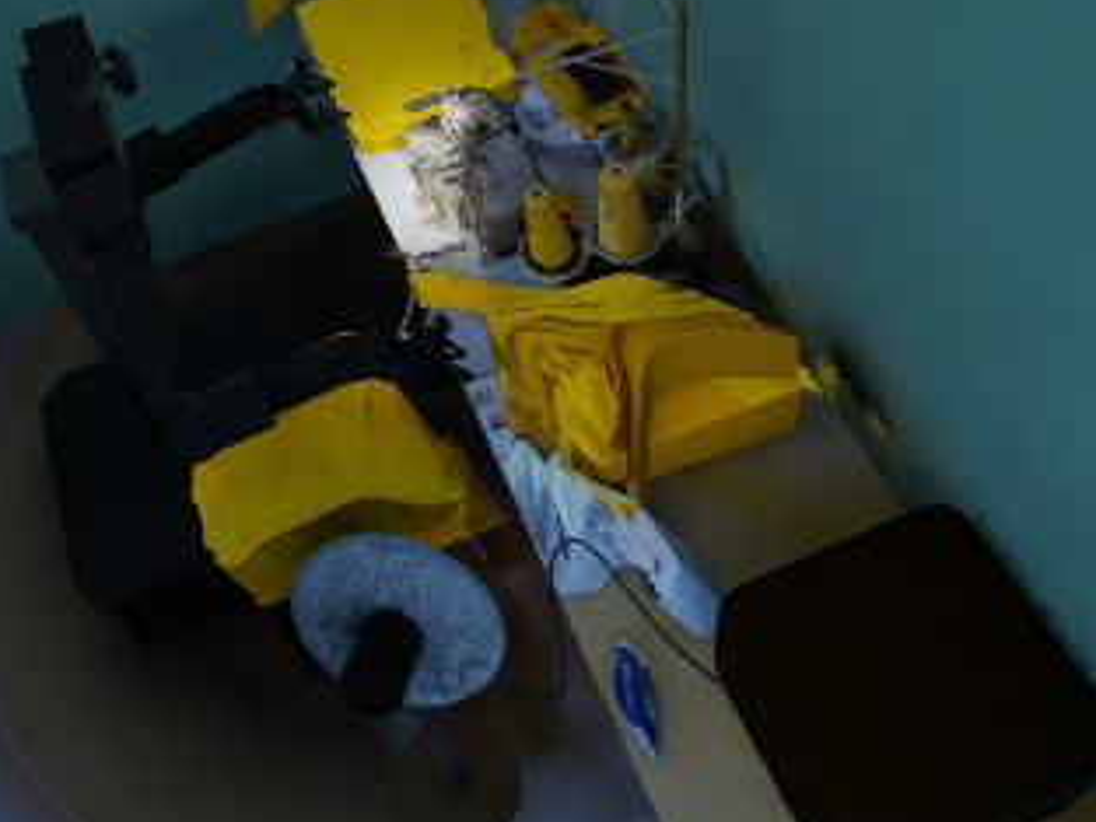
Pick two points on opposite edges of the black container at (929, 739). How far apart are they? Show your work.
Physical size ≈ 40.5 cm
Opposite edges: (765, 765), (1046, 625)
Size in pixels = sqrt((1046 - 765)^2 + (765 - 625)^2) = 314 px
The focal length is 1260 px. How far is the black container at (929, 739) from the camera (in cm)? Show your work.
Depth = focal length * physical size / size in pixels = 1260 * 40.5 / 314 = 162.5 cm
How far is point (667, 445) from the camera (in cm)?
195.7
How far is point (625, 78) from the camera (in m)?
2.44
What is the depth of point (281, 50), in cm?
304.8
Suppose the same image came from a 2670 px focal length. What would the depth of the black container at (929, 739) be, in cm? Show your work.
Depth = focal length * physical size / size in pixels = 2670 * 40.5 / 314 = 344.4 cm
